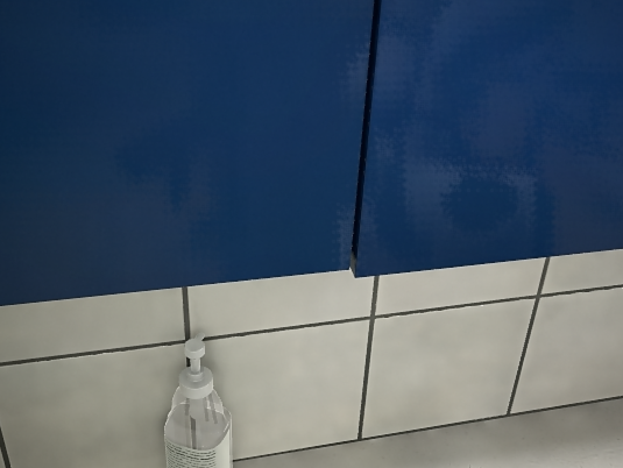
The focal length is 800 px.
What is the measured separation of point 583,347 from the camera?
99.9 centimetres

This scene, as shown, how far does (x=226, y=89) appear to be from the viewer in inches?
11.37

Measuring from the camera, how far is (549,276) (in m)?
0.913

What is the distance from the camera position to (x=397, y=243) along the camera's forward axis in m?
0.346

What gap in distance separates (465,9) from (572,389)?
2.799 feet

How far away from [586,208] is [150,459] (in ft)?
2.312

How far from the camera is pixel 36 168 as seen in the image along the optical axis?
0.952 ft

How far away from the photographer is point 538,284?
3.006ft

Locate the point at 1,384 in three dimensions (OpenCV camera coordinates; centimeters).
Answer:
(-31.4, 15.3, 82.1)

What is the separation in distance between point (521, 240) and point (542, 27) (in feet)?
0.332

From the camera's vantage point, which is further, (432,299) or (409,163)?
(432,299)

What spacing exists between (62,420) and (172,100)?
66.7 centimetres

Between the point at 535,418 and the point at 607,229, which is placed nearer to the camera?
the point at 607,229

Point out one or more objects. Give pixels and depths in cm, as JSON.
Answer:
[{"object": "soap pump bottle", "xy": [196, 435], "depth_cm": 84.6}]

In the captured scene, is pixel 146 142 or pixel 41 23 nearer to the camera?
pixel 41 23

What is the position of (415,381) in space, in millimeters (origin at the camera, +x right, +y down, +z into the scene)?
(125, 177, 961)

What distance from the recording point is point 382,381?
94.8 cm

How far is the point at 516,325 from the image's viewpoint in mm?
947
